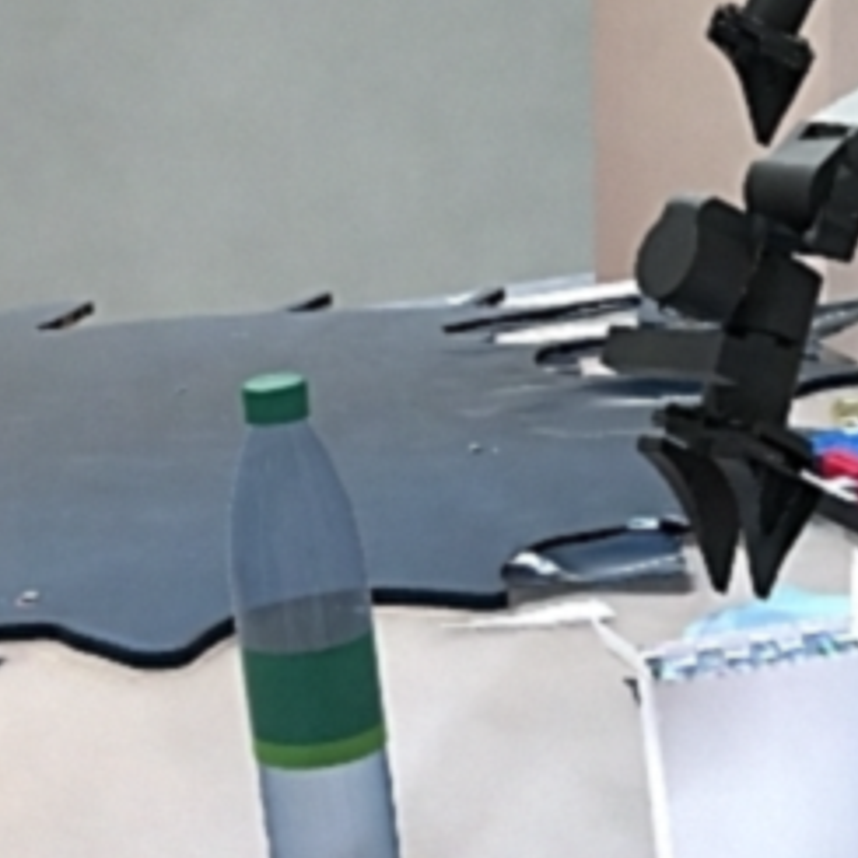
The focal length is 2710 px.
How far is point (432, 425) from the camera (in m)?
2.298
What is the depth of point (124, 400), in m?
2.519
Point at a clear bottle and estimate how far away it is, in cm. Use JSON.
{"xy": [344, 730], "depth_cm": 127.5}
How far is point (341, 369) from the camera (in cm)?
254.7
